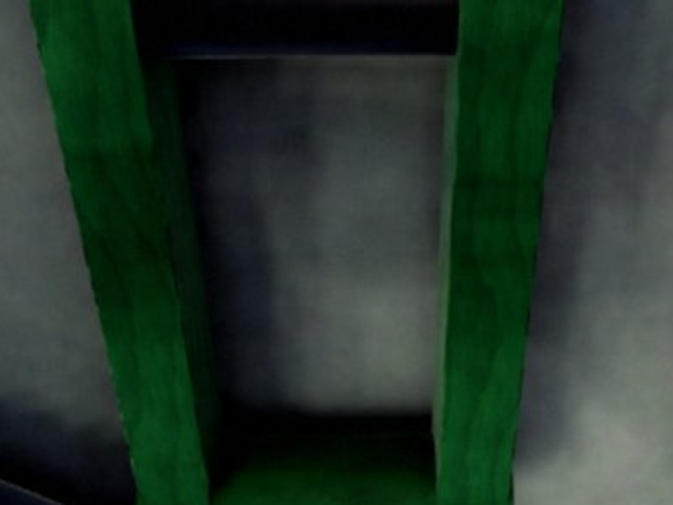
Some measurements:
Query: Identify whichever of the surface at (358, 35) and the surface at (295, 199) lies farther from the camera.
Result: the surface at (295, 199)
Query: Identify whichever of the surface at (409, 340) and the surface at (80, 19) lies farther from the camera.
Result: the surface at (409, 340)
Query: Identify whichever of the surface at (19, 14) and the surface at (540, 492) lies farther from the camera.
Result: the surface at (540, 492)
Query: Along the viewing direction, how far away is the surface at (257, 181)?
Result: 0.135 metres
Query: How far is the surface at (257, 181) away from the surface at (540, 492)?
Result: 0.089 metres
